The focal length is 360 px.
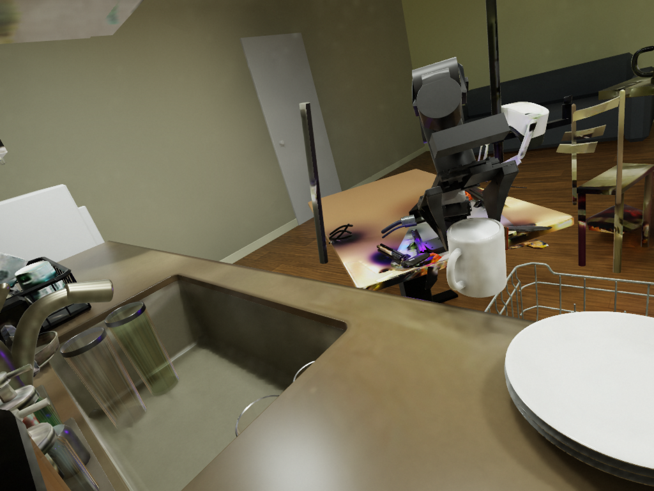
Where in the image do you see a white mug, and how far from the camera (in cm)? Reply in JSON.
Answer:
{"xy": [487, 267], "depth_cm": 51.0}

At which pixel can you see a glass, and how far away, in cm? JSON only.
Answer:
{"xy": [131, 330], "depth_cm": 87.8}

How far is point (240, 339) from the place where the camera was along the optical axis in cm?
97.6

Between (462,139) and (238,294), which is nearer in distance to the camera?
(462,139)

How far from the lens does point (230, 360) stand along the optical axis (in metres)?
1.017

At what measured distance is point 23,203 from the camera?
1.627 meters

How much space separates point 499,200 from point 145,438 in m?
0.899

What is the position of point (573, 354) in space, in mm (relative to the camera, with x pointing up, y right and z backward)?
(-121, 273, -394)

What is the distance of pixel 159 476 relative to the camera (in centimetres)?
71.9

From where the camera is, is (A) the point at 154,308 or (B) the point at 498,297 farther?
(B) the point at 498,297

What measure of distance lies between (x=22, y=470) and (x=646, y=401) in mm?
452

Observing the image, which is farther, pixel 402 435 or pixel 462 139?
pixel 462 139

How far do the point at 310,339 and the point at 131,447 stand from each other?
49.9 cm

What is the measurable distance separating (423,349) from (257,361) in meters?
0.584

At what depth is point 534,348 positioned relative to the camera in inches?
15.91

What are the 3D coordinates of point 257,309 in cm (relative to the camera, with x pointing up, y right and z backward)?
(-14.7, -16.1, -82.5)

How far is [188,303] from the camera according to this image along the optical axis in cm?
112.0

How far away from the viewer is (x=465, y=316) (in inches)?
21.46

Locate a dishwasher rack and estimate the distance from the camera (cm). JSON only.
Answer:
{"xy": [584, 280], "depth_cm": 84.4}

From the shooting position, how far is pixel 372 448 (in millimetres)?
386
